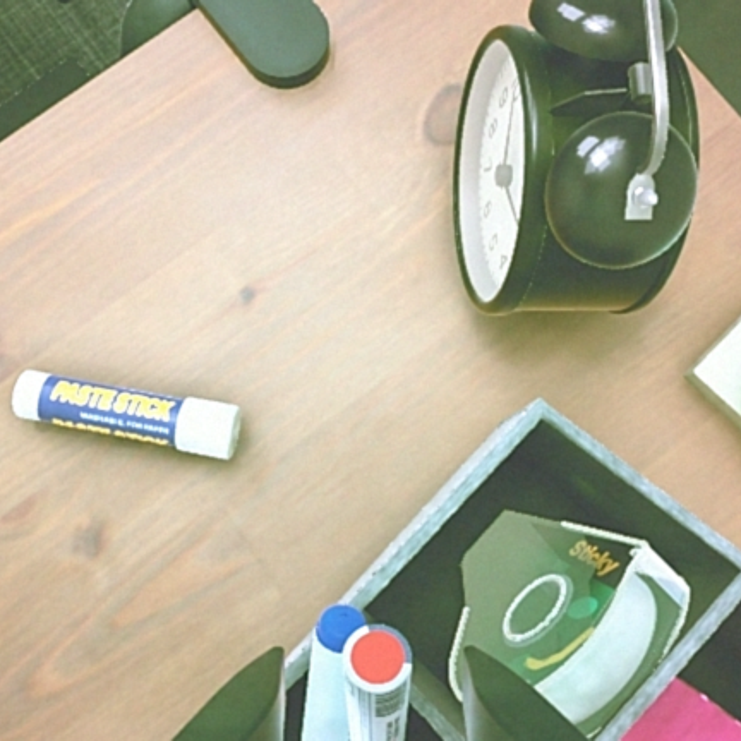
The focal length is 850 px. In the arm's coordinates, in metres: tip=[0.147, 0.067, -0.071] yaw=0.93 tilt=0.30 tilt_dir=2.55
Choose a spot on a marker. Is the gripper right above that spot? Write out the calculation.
Marker: at (369, 709)
Spot straight below the gripper: (369, 680)
Gap right in the image ≈ 0.000 m
Gap up in the image ≈ -0.009 m
Image right, in the arm's axes = (cos(yaw), sin(yaw)) = (cos(0.93), sin(0.93)) = (0.598, 0.802)
Image up, in the arm's axes = (-sin(yaw), cos(yaw)) = (-0.802, 0.598)
Move = gap right × image right + gap up × image up = 0.000 × (0.598, 0.802) + (-0.009) × (-0.802, 0.598) = (0.007, -0.005) m
New position = tip + move = (0.147, 0.067) + (0.007, -0.005) = (0.154, 0.062) m
Length of the move = √(0.007² + (-0.005)²) = 0.009 m
Lined up (within 0.02 m)? 0.009 < 0.02, so yes
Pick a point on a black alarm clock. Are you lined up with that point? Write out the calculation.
Black alarm clock: at (585, 220)
Spot straight below the gripper: (369, 680)
Gap right in the image ≈ 0.060 m
Gap up in the image ≈ 0.118 m
Image right, in the arm's axes = (cos(yaw), sin(yaw)) = (cos(0.93), sin(0.93)) = (0.598, 0.802)
Image up, in the arm's axes = (-sin(yaw), cos(yaw)) = (-0.802, 0.598)
Move = gap right × image right + gap up × image up = 0.060 × (0.598, 0.802) + 0.118 × (-0.802, 0.598) = (-0.059, 0.119) m
New position = tip + move = (0.147, 0.067) + (-0.059, 0.119) = (0.088, 0.186) m
Length of the move = √((-0.059)² + 0.119²) = 0.133 m
Lined up (within 0.02 m)? 0.133 ≥ 0.02, so no
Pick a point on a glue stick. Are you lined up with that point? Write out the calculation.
Glue stick: at (148, 417)
Spot straight below the gripper: (369, 680)
Gap right in the image ≈ -0.081 m
Gap up in the image ≈ 0.075 m
Image right, in the arm's axes = (cos(yaw), sin(yaw)) = (cos(0.93), sin(0.93)) = (0.598, 0.802)
Image up, in the arm's axes = (-sin(yaw), cos(yaw)) = (-0.802, 0.598)
Move = gap right × image right + gap up × image up = -0.081 × (0.598, 0.802) + 0.075 × (-0.802, 0.598) = (-0.109, -0.020) m
New position = tip + move = (0.147, 0.067) + (-0.109, -0.020) = (0.038, 0.047) m
Length of the move = √((-0.109)² + (-0.020)²) = 0.111 m
Lined up (within 0.02 m)? 0.111 ≥ 0.02, so no
